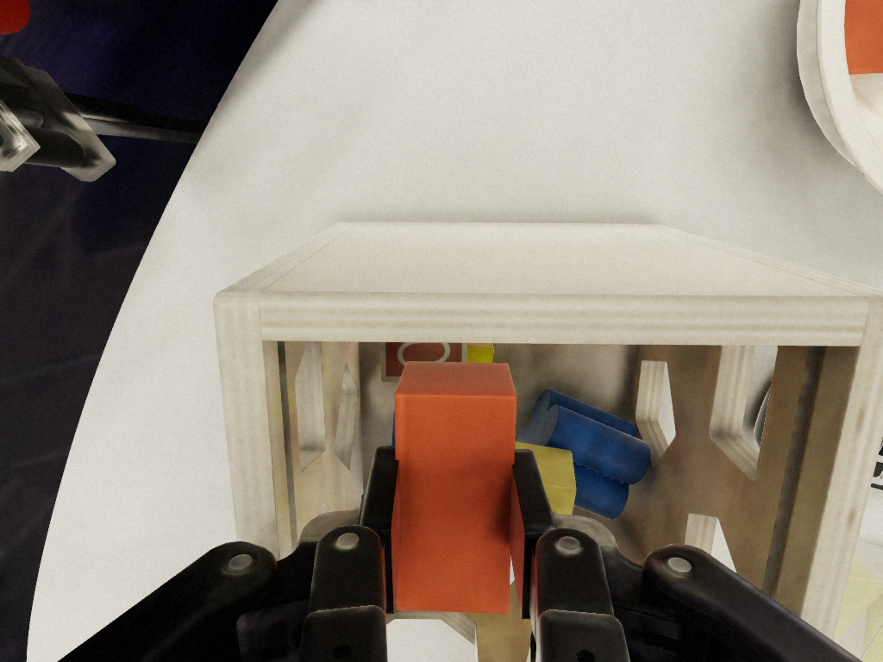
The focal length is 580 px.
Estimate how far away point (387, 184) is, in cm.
24.6
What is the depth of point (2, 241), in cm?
100.4
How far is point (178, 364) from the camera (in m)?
0.269
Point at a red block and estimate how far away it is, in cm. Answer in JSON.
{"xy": [472, 484], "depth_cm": 14.2}
